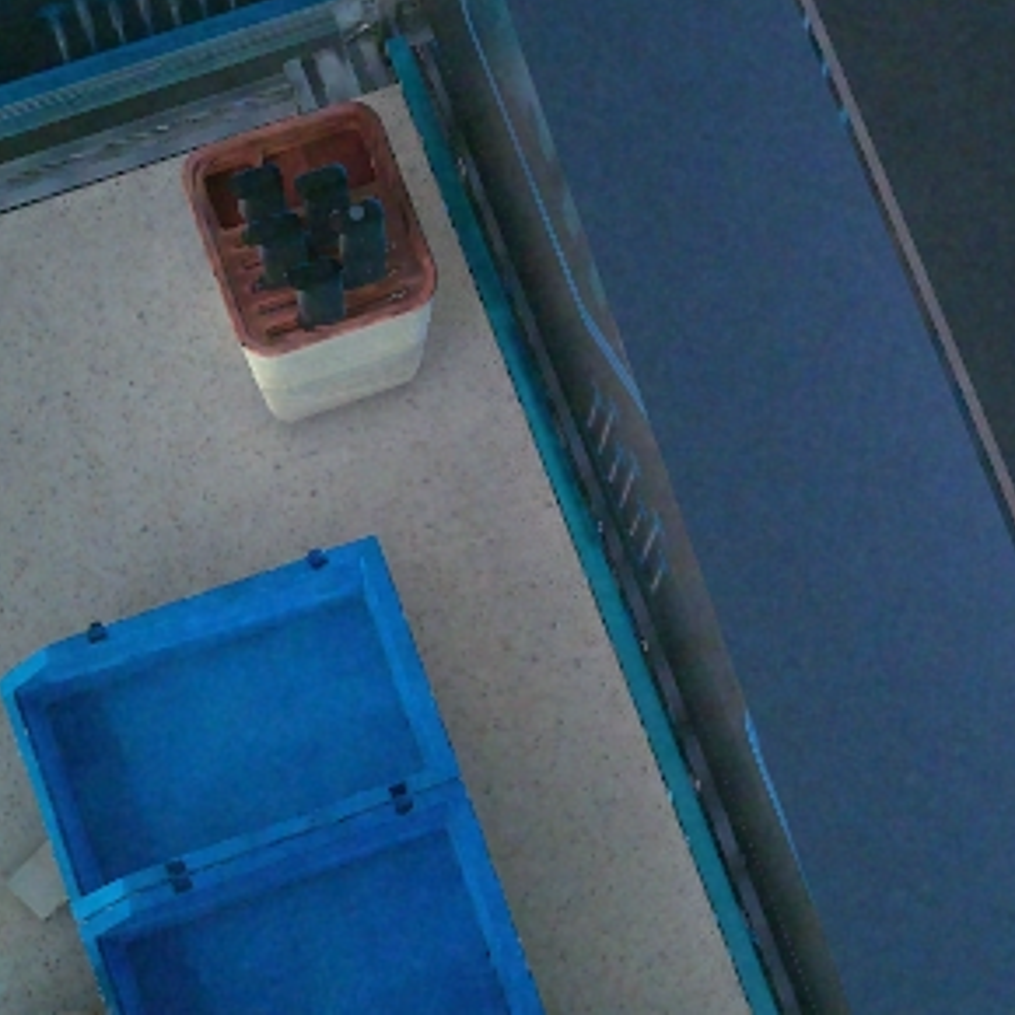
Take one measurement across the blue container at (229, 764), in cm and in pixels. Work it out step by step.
Actual span ≈ 24.2 cm
Edges: (35, 791), (419, 654)
Span in the image = sqrt((419 - 35)^2 + (791 - 654)^2) = 408 px
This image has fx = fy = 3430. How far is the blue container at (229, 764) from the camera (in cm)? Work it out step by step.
Distance from the camera = focal length * actual span / span in the image = 3430 * 24.2 / 408 = 203.4 cm
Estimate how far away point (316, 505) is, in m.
2.117
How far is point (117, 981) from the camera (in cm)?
199.0
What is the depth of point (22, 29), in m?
2.092
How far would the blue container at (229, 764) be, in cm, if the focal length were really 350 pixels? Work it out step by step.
Distance from the camera = focal length * actual span / span in the image = 350 * 24.2 / 408 = 20.8 cm
